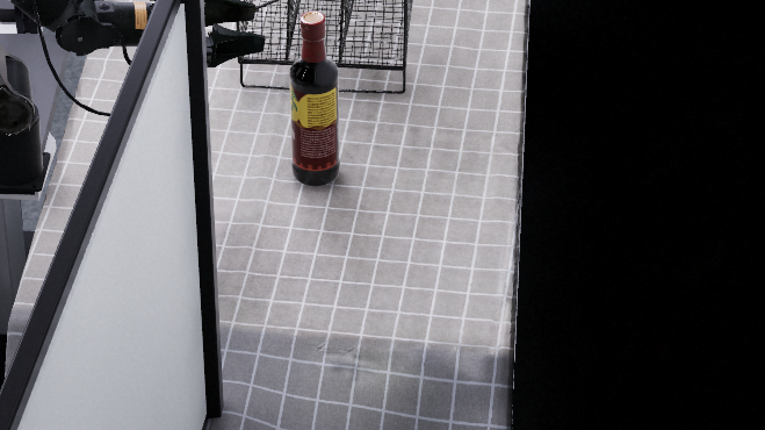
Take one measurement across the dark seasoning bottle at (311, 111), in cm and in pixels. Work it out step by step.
Actual size: about 6.2 cm
Opposite edges: (290, 112), (338, 111)
Size in the image = sqrt((338 - 290)^2 + (112 - 111)^2) = 48 px
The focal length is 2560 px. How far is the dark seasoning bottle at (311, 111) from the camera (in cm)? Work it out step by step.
Depth = focal length * actual size / size in the image = 2560 * 6.2 / 48 = 330.7 cm
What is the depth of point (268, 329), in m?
3.079
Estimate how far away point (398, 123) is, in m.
3.422
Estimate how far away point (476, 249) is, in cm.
320.0
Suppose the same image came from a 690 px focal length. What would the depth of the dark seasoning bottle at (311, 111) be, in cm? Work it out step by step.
Depth = focal length * actual size / size in the image = 690 * 6.2 / 48 = 89.1 cm
